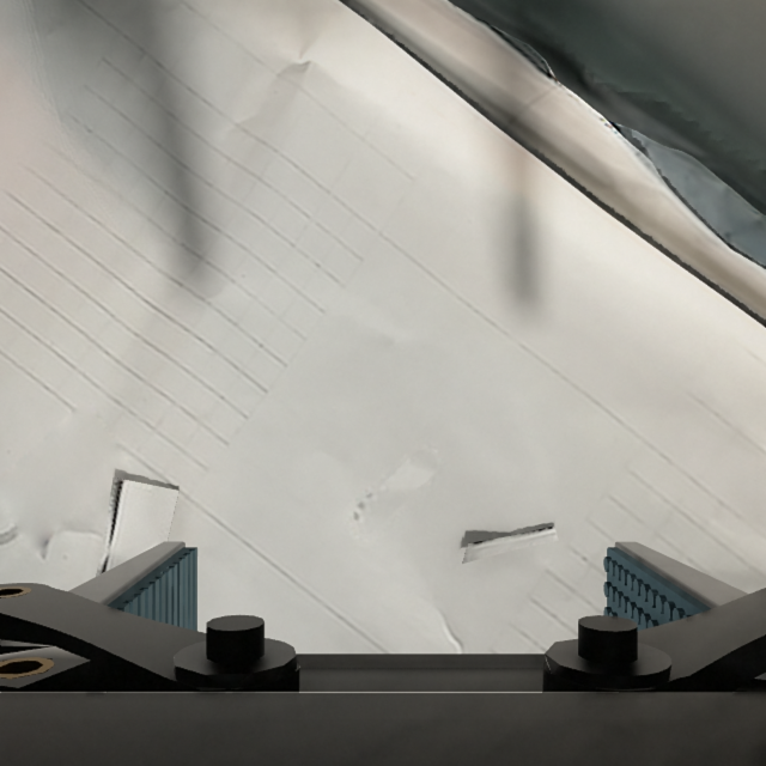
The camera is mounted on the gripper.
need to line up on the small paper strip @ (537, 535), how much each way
4.3 cm to the right, then 0.1 cm up.

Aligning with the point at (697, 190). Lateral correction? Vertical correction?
8.7 cm to the right, then 10.2 cm up.

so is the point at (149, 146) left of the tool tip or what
Yes.

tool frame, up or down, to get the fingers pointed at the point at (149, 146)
Up.

